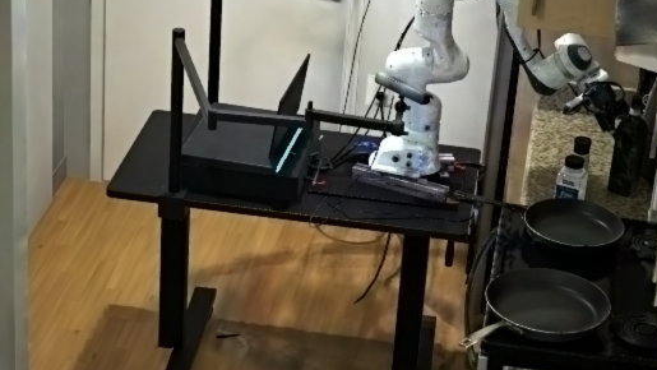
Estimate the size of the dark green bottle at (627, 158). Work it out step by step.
Physical size: about 27.0 cm
Edges: (621, 196), (635, 109)
Size in pixels = sqrt((635 - 621)^2 + (196 - 109)^2) = 88 px
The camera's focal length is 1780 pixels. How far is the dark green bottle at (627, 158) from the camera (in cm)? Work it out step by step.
Depth = focal length * physical size / size in pixels = 1780 * 27.0 / 88 = 546.1 cm
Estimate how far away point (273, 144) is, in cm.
525.9
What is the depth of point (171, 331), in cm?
579.2
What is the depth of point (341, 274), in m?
6.559
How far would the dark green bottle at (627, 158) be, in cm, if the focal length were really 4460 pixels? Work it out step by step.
Depth = focal length * physical size / size in pixels = 4460 * 27.0 / 88 = 1368.4 cm
